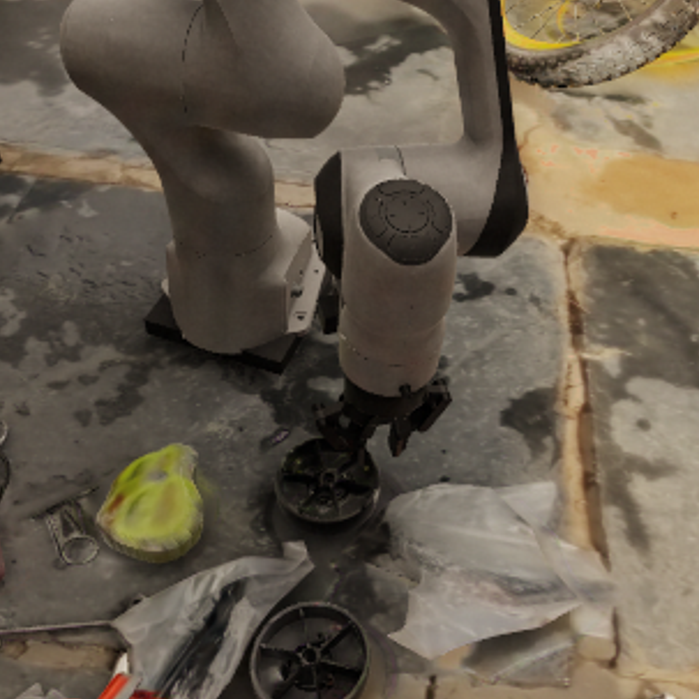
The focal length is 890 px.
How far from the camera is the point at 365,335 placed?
0.713 m

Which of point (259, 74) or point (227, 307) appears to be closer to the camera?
point (259, 74)

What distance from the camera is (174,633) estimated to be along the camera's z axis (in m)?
0.850

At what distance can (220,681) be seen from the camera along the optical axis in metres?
0.804

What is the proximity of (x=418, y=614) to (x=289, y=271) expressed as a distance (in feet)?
1.381

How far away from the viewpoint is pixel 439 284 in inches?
26.01

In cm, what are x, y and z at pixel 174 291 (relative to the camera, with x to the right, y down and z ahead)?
(-19.6, -6.7, 106.9)

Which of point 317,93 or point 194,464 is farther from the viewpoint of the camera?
point 194,464

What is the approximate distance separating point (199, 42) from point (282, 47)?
2.80 inches

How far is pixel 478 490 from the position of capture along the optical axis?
939 mm

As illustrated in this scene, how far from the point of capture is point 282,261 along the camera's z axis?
40.58 inches

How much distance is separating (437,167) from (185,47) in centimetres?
24.9

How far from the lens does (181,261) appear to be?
1004mm

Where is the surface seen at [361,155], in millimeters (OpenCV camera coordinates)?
(11, -156, 726)

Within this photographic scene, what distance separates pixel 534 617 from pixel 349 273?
1.310ft

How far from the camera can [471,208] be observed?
0.723 meters

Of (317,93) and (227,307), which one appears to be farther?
(227,307)
